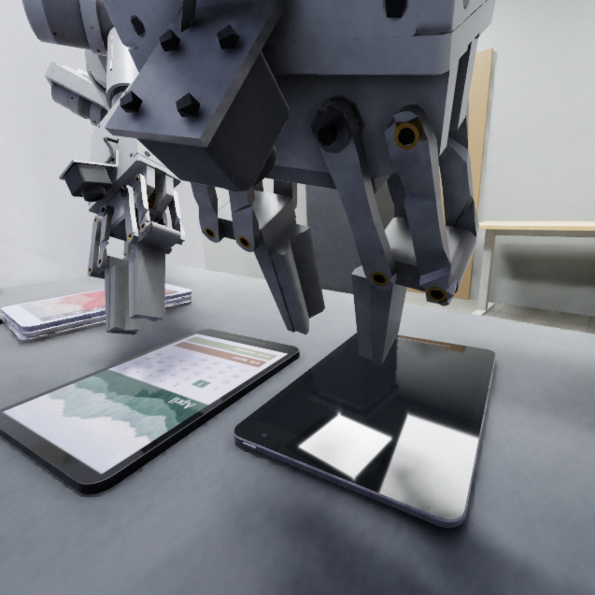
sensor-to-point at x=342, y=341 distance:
35.1 cm
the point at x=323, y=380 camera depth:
25.9 cm
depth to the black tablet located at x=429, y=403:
22.0 cm
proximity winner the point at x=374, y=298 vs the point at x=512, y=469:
the point at x=374, y=298
